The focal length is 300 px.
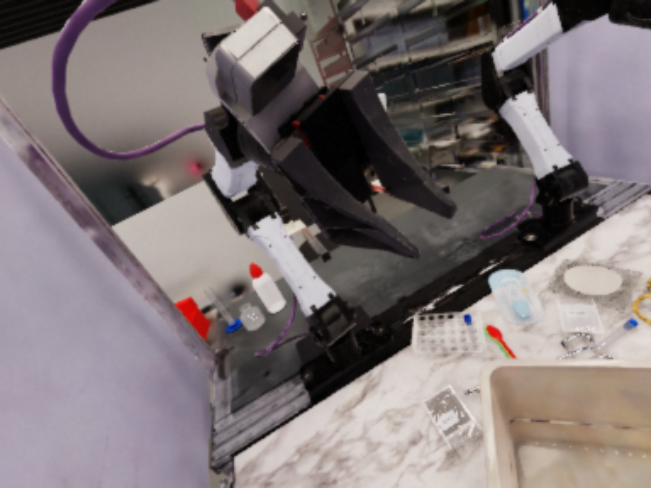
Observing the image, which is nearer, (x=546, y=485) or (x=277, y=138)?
(x=277, y=138)

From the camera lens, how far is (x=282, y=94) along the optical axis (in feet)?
0.67

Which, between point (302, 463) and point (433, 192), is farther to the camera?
point (302, 463)

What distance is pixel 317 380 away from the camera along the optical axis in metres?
0.59

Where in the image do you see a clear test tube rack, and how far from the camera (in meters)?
(456, 327), 0.553 meters

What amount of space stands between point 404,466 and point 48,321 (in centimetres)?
52.6

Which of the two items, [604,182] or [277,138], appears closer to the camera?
[277,138]

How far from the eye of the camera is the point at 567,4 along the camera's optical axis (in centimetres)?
44.2

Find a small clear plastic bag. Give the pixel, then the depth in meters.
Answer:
[570, 316], 0.502 meters

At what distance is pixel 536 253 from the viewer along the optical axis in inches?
26.63

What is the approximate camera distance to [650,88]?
0.64 meters

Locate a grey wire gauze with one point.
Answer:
(587, 280)

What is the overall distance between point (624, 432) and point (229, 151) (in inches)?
21.79

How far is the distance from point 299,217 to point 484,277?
1373mm

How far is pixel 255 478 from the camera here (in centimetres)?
51.0

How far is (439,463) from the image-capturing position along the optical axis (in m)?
0.41

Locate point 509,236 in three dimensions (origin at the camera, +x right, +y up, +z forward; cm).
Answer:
(49.6, 2.1, 76.2)

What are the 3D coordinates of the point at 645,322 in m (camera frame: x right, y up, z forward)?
(0.524, -0.128, 0.448)

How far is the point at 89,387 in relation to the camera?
419 mm

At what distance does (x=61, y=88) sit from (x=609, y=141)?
1.12 metres
